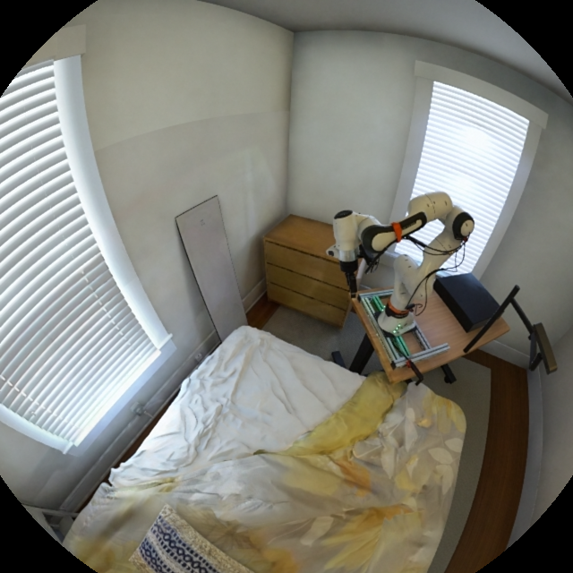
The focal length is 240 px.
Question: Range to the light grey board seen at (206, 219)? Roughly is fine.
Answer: 1.4 m

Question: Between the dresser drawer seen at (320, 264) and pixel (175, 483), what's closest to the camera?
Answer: Pixel (175, 483)

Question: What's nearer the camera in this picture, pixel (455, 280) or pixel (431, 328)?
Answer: Pixel (431, 328)

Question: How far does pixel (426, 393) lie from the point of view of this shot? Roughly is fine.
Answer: 0.9 m

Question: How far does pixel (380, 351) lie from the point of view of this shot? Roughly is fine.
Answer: 1.1 m

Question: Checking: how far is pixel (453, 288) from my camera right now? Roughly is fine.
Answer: 1.3 m

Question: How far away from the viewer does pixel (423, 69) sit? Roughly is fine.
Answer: 0.9 m

